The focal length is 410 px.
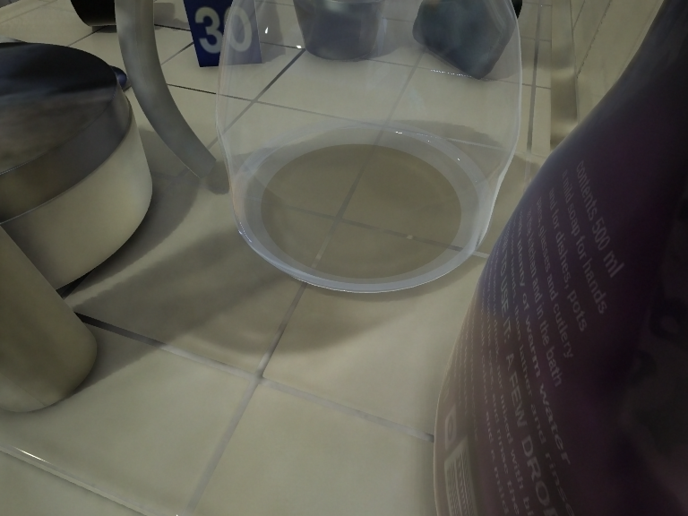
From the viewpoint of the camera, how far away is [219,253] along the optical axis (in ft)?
0.762

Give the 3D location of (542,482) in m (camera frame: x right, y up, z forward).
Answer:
(0.032, -0.036, 0.066)

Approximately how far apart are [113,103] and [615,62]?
0.296 meters

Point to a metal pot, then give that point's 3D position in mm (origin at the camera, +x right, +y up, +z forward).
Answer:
(80,234), at (-129, 12, 201)

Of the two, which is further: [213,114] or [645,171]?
[213,114]

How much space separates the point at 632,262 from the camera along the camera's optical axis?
52 mm

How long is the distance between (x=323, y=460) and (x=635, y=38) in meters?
0.281

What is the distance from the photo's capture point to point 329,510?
150mm

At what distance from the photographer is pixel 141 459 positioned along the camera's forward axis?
0.161 metres

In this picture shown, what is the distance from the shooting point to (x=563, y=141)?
0.284ft

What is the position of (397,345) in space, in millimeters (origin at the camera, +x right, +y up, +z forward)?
(25, -42, 195)

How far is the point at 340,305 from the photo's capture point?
210 millimetres

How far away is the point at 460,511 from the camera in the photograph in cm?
10.7

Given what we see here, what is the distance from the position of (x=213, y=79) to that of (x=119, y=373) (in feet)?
0.925

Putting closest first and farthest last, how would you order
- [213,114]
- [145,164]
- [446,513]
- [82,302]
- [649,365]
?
[649,365]
[446,513]
[82,302]
[145,164]
[213,114]

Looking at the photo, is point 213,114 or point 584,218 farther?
point 213,114

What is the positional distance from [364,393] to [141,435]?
0.303 ft

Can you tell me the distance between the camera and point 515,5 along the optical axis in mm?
325
